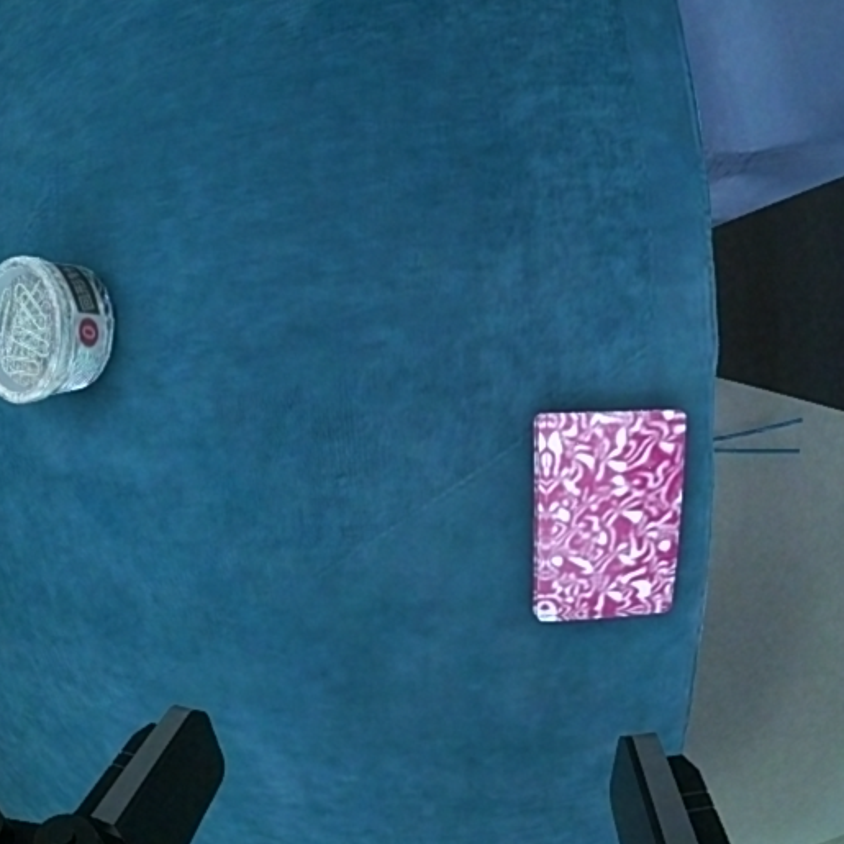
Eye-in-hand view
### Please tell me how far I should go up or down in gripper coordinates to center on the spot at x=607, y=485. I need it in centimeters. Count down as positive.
-2.2

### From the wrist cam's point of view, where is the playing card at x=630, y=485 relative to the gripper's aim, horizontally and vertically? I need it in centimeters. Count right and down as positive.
+7.1, -2.2

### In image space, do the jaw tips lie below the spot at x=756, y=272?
yes

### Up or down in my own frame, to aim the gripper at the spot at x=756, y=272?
up

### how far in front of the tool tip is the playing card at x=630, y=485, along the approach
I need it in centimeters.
10.9

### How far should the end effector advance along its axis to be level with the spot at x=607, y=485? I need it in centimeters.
10.9

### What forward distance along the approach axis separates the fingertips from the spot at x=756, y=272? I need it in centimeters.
30.8

